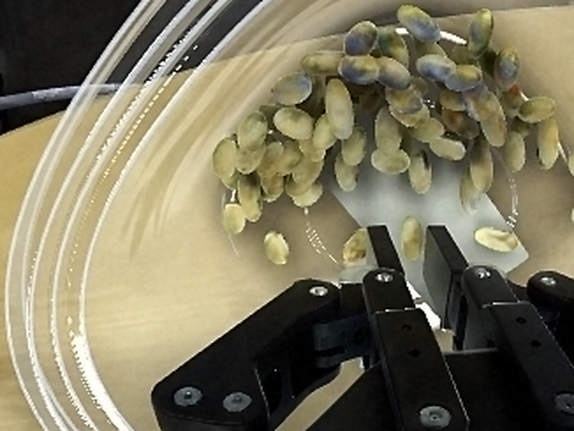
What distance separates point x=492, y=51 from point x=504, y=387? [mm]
Around 115 mm.
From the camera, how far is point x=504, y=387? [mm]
Around 84 mm.
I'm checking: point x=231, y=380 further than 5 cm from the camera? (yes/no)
Yes.
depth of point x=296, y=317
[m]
Around 0.110 m.
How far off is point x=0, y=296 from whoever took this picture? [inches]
Around 8.4 in.
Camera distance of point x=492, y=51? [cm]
Around 14.7 cm.
